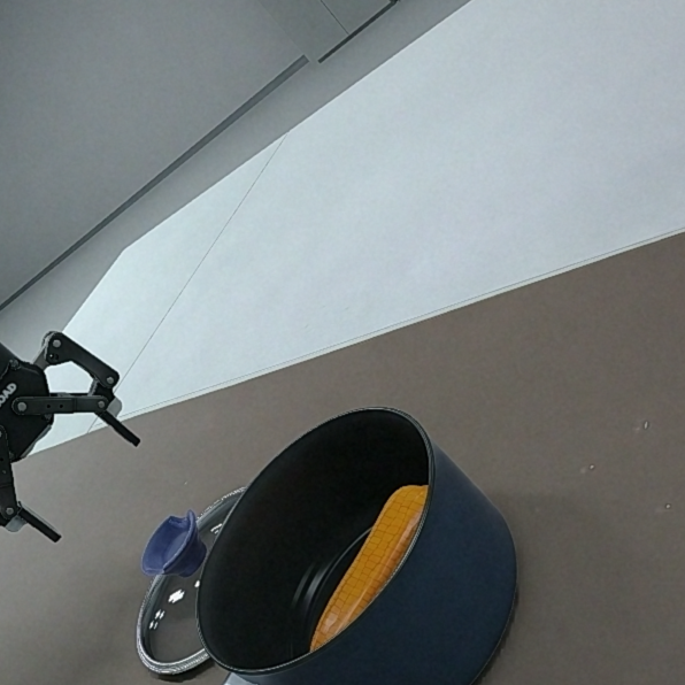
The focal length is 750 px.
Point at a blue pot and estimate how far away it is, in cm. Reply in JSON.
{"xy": [245, 629], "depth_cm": 46.0}
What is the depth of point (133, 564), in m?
0.750
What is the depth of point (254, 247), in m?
1.192
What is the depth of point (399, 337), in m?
0.656
